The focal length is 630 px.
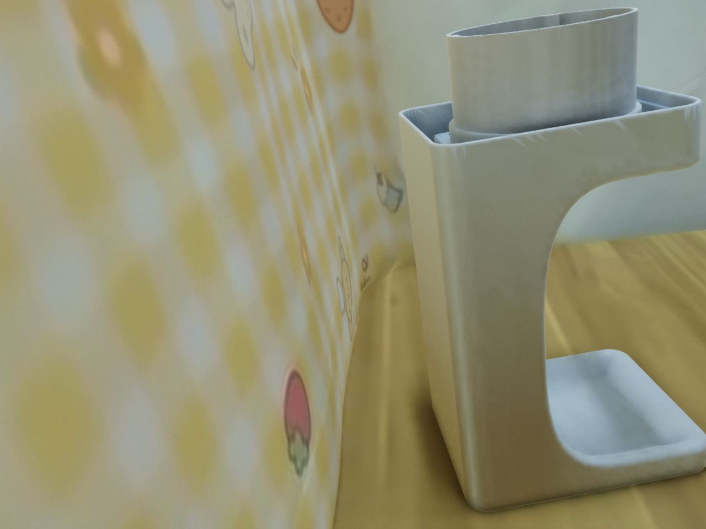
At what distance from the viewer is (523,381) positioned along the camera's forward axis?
0.294 m

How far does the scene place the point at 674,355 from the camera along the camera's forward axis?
423 mm

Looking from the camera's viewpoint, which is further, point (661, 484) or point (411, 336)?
point (411, 336)

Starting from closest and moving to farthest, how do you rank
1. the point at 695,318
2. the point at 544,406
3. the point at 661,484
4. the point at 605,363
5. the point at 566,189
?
1. the point at 566,189
2. the point at 544,406
3. the point at 661,484
4. the point at 605,363
5. the point at 695,318

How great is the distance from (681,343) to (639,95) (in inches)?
8.15

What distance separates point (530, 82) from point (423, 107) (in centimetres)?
9.3

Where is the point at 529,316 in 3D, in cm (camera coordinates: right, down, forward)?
(7.9, 2.3, 28.1)

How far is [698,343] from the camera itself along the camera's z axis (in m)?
0.431

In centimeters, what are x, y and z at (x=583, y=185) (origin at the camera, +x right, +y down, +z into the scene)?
(9.5, -3.3, 26.1)

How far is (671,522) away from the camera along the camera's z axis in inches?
11.79

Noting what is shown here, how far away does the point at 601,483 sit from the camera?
1.054 feet

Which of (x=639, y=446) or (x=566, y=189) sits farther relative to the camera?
(x=639, y=446)

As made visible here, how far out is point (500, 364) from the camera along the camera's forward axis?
0.949 ft

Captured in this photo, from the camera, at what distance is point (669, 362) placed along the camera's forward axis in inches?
16.39

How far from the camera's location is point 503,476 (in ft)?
1.029

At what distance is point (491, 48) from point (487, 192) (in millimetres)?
60

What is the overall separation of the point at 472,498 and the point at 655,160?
0.610ft

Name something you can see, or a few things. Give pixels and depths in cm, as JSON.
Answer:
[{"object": "white hollow cylinder", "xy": [533, 75], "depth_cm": 25.6}, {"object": "white cup dispenser", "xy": [492, 383], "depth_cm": 29.3}]
